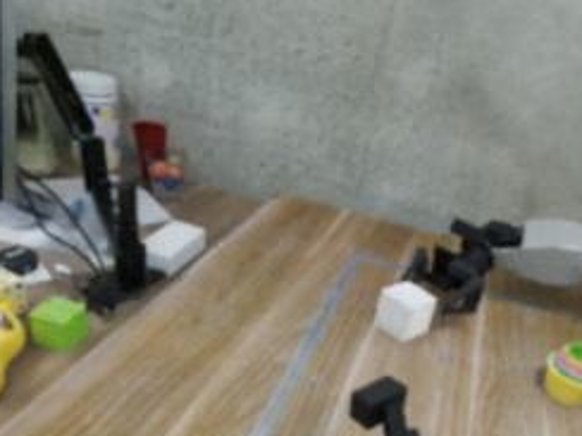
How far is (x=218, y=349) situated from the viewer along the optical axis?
0.806 metres

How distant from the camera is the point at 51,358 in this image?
0.805m

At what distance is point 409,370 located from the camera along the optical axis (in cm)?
80.9

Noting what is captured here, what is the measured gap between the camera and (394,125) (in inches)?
50.07

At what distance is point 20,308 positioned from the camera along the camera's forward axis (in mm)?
892

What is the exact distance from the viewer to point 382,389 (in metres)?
0.425

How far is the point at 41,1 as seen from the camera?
148.5 cm

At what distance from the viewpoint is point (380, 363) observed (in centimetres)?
81.8

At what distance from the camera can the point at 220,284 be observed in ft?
3.190
